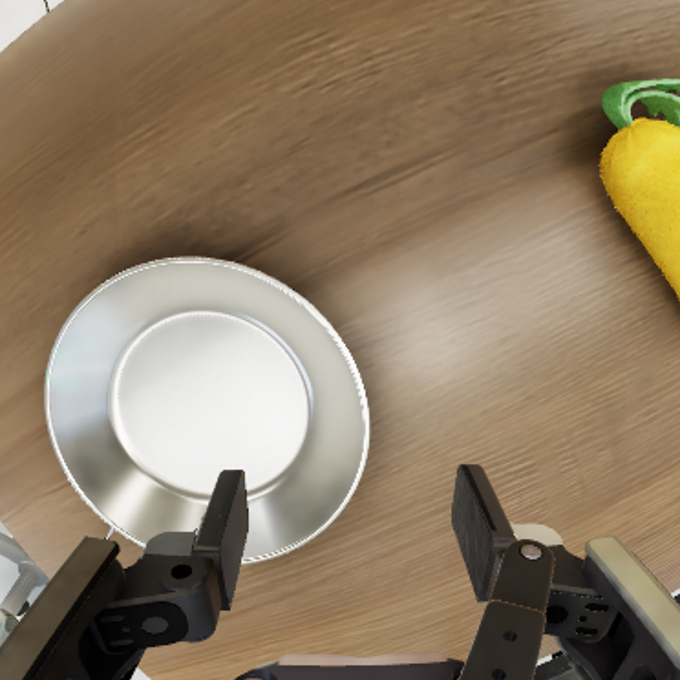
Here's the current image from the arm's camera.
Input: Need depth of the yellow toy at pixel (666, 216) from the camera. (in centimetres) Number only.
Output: 16.1
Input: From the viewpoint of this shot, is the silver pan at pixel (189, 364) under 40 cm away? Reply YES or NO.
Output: YES
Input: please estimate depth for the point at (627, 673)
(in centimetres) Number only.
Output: 7.5
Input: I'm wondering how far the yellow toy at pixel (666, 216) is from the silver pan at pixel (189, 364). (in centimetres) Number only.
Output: 20.1
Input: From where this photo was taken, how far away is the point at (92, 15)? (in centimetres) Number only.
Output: 16.6
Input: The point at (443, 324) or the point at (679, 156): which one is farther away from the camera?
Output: point at (443, 324)
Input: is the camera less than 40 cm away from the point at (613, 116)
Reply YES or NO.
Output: YES
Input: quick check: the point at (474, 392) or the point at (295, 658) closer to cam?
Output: point at (295, 658)
